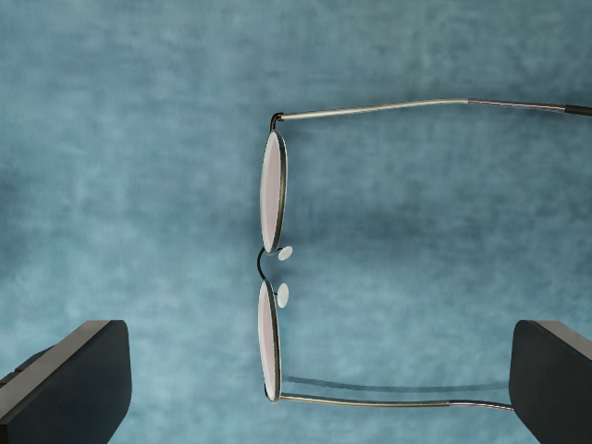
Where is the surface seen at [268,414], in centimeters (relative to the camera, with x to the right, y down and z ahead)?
(-1.5, 10.5, 22.1)

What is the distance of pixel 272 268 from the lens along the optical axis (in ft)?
0.681

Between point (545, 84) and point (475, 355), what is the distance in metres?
0.141

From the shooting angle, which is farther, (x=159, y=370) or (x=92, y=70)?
(x=159, y=370)

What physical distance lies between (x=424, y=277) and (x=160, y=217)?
0.451 feet

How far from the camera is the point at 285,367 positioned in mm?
216

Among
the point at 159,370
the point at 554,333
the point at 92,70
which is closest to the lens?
the point at 554,333

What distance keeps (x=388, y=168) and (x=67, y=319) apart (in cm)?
18.2

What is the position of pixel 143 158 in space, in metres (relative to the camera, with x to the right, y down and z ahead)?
(-0.074, -0.031, 0.198)

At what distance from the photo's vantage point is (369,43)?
0.191 m

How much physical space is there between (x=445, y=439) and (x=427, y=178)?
145 millimetres

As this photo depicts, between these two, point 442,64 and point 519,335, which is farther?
point 442,64

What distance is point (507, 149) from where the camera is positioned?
19.9cm

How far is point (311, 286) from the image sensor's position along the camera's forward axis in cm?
20.9

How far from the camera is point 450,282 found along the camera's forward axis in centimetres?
21.0

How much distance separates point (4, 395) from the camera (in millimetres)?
58

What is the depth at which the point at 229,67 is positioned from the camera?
0.628 feet
